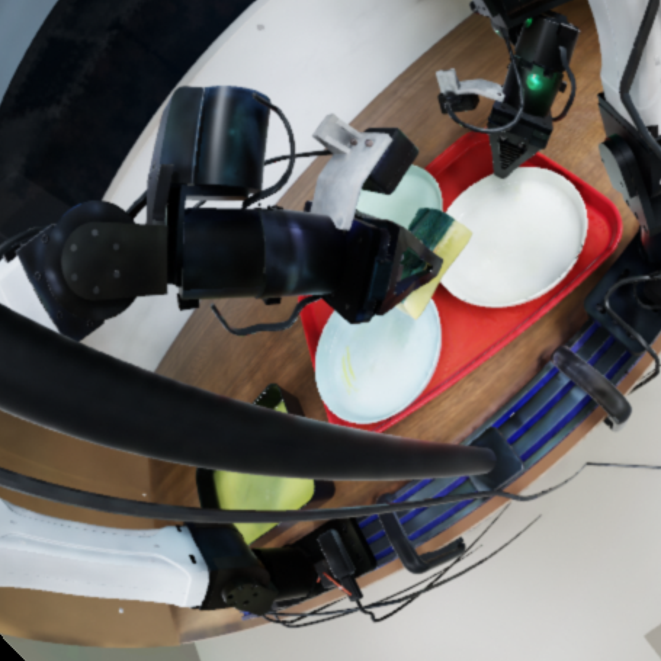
the surface at (x=570, y=233) minus the surface at (x=268, y=266) depth	8.6 centimeters.
measured distance the white plate at (x=526, y=252) to the black cable at (x=211, y=516)	35.5 centimeters.
the black cable at (x=211, y=516) depth estimate	10.1 centimeters.
estimated depth of the white plate at (x=526, y=252)	31.5 centimeters.
estimated 3D distance, the surface at (x=570, y=233) to the surface at (x=552, y=369)	14.4 centimeters.
camera-to-surface at (x=286, y=339) distance	57.8 centimeters.
depth of the surface at (x=602, y=227)	26.4 centimeters.
